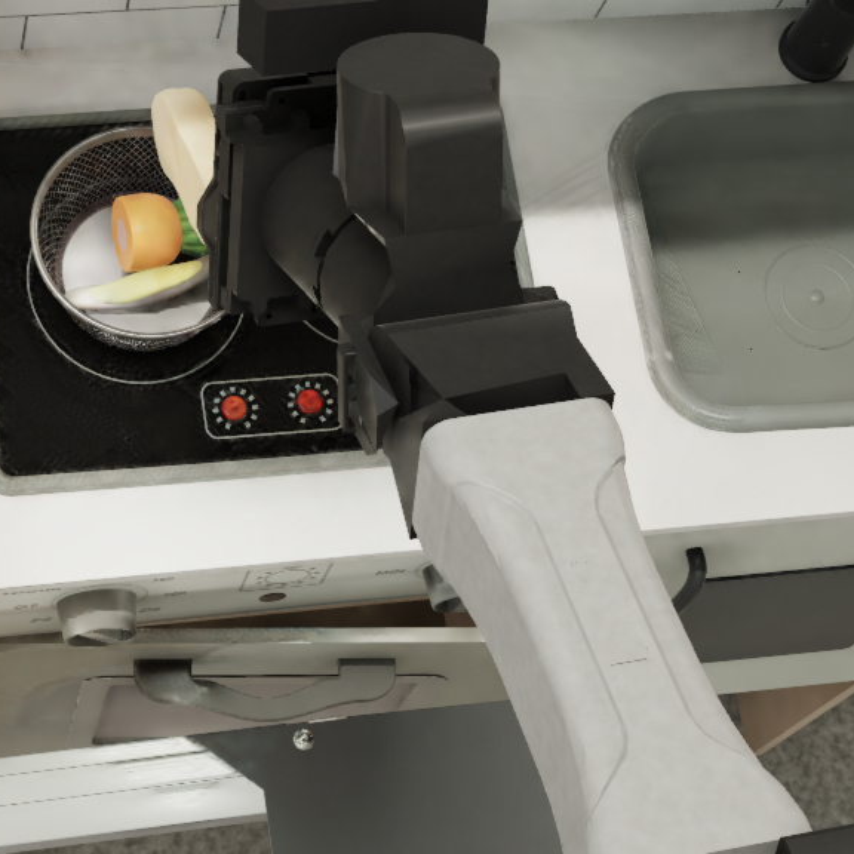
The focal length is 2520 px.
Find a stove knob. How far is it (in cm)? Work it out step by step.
Pixel: (94, 626)
Endpoints: (60, 622), (136, 613)
Span in the image = √((136 - 60)² + (622 - 613)²) = 77 px
Actual span ≈ 3.7 cm
Distance = focal length · actual span / span in the image = 2520 · 3.7 / 77 = 121.1 cm
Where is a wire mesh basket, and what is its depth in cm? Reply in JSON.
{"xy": [172, 318], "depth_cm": 121.3}
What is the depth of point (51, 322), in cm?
120.7
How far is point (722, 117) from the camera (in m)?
1.303
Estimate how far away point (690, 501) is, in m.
1.225
